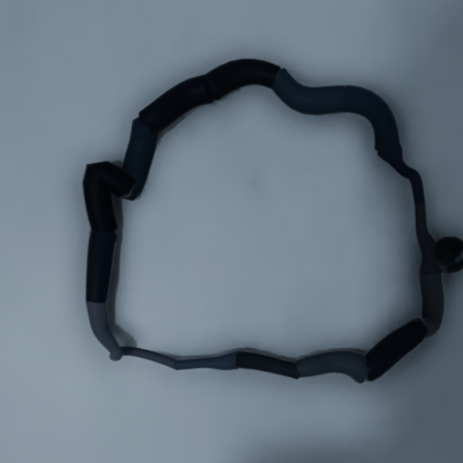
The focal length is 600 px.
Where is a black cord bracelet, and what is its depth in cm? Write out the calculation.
Position in the image: (104, 173)
Opposite edges: (84, 203), (429, 231)
Size in the image = √((429 − 84)² + (231 − 203)²) = 346 px
Actual size ≈ 7.3 cm
Distance = focal length × actual size ÷ size in the image = 600 × 7.3 ÷ 346 = 12.7 cm
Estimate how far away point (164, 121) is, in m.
0.127
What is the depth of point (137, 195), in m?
0.131
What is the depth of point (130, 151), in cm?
13.0
